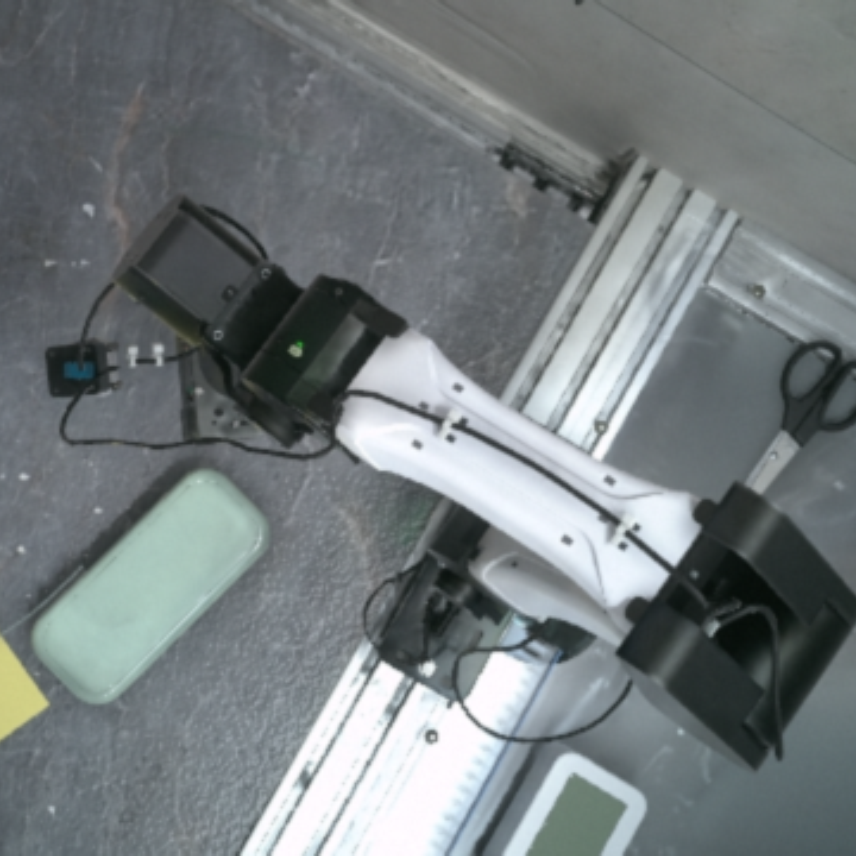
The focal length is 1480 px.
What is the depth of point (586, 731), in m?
1.033
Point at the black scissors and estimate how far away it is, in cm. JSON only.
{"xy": [802, 424], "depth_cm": 108.8}
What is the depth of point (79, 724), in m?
1.033
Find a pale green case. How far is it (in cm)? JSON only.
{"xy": [155, 607], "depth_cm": 101.5}
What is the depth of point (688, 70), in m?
0.943
